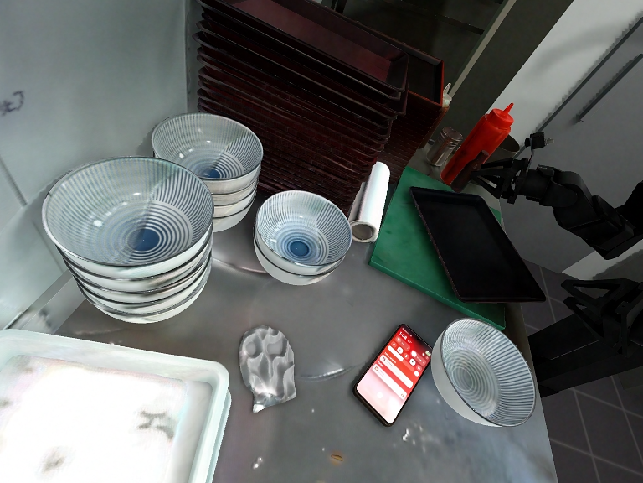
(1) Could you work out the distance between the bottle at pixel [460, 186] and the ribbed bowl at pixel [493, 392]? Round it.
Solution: 0.45 m or so.
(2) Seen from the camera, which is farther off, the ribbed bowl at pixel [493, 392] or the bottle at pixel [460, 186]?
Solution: It would be the bottle.
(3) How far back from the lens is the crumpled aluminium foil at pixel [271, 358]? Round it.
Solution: 0.47 m or so.
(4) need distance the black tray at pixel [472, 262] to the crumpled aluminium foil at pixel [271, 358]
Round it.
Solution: Close to 0.49 m.
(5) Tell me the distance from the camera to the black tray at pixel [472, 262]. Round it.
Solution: Approximately 0.71 m.
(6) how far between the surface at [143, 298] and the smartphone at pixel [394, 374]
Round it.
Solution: Looks like 0.38 m.
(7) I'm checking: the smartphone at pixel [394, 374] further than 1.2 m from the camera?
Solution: Nope
